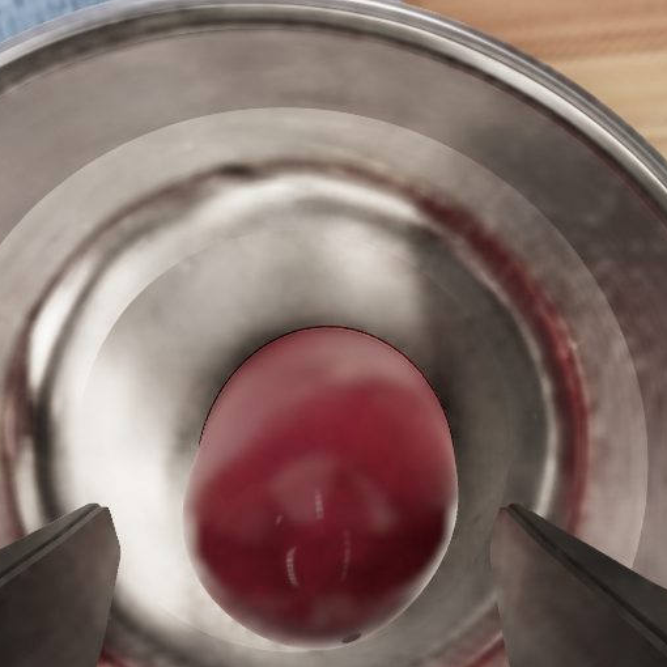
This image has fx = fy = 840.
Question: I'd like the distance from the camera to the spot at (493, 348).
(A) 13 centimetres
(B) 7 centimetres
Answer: A

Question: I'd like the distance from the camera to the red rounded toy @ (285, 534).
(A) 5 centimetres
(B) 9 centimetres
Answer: B

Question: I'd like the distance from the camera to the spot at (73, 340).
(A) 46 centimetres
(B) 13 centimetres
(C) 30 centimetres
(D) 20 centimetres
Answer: B

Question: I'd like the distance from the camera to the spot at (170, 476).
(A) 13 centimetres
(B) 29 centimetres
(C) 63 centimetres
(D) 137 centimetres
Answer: A

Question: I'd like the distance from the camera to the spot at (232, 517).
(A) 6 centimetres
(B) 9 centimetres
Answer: B

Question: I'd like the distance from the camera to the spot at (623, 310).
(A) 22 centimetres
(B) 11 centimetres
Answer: B

